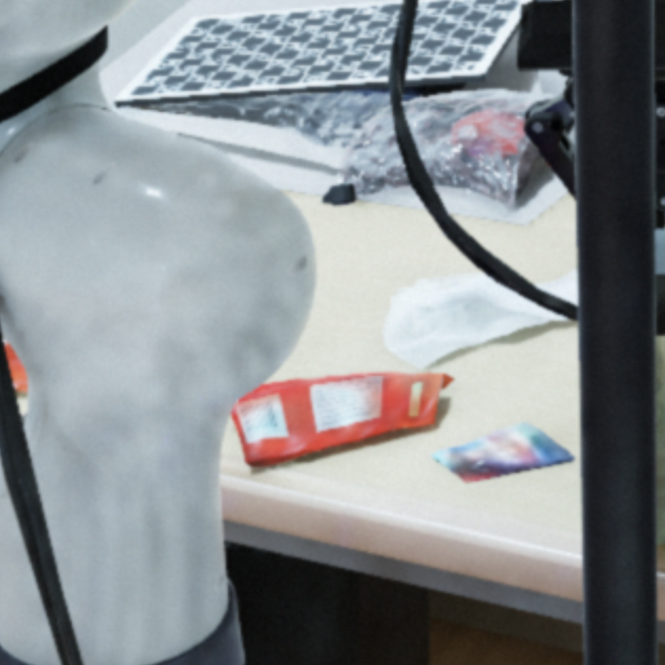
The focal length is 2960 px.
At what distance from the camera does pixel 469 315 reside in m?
1.98

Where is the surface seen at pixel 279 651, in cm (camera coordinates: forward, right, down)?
(252.2, -4.5, 27.1)

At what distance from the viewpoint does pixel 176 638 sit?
1.33 m

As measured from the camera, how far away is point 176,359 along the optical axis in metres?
1.19

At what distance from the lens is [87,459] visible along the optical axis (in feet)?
4.13

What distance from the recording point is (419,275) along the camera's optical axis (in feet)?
6.75

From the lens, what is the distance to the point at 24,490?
122.5 cm

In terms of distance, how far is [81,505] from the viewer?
127.8 cm

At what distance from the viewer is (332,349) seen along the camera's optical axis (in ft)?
6.46

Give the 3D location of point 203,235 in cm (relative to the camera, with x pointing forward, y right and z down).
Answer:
(118.4, -5.1, -3.9)

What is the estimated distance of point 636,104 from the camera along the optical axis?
0.96 m
